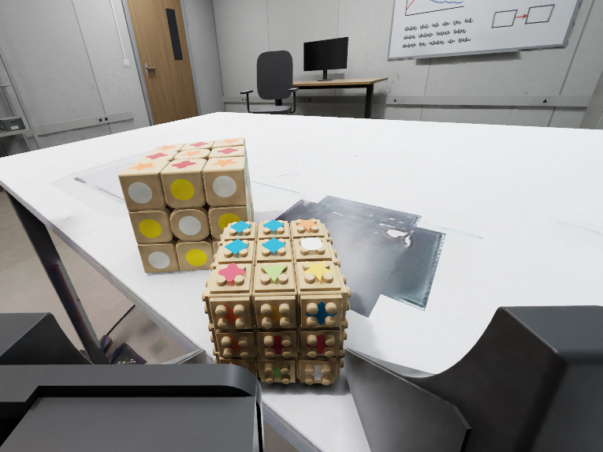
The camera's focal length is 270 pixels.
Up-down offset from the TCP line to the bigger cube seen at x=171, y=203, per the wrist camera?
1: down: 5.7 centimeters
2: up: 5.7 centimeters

2

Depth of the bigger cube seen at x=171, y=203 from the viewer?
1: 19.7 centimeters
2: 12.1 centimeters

1

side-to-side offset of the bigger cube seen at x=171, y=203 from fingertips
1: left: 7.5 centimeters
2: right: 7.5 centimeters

1

